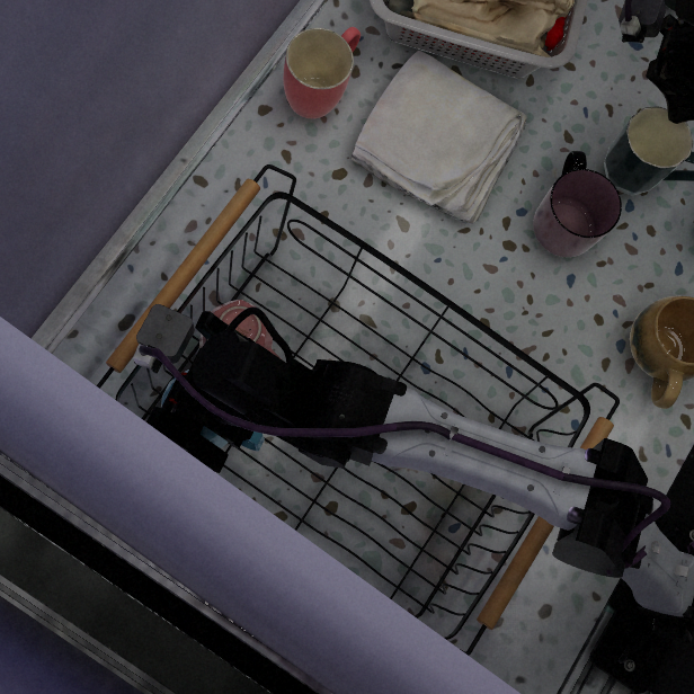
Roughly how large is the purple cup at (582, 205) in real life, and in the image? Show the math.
Actual span ~ 11.3 cm
Endpoints: (555, 254), (601, 173)
Span in pixels = sqrt((601 - 555)**2 + (254 - 173)**2) = 93 px
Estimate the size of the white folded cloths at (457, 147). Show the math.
Actual span ~ 18.0 cm
Endpoints: (377, 102), (501, 172)
Span in pixels = sqrt((501 - 377)**2 + (172 - 102)**2) = 142 px
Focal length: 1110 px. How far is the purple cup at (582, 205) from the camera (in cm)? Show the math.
Distance = focal length * actual span / span in pixels = 1110 * 11.3 / 93 = 134.9 cm
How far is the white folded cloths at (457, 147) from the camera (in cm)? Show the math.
Distance = focal length * actual span / span in pixels = 1110 * 18.0 / 142 = 140.7 cm
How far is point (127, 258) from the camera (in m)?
1.34
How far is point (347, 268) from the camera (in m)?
1.37
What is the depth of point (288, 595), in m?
0.52
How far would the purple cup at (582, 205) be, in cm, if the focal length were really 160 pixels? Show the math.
Distance = focal length * actual span / span in pixels = 160 * 11.3 / 93 = 19.4 cm
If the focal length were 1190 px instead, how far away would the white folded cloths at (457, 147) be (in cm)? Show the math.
Distance = focal length * actual span / span in pixels = 1190 * 18.0 / 142 = 150.8 cm
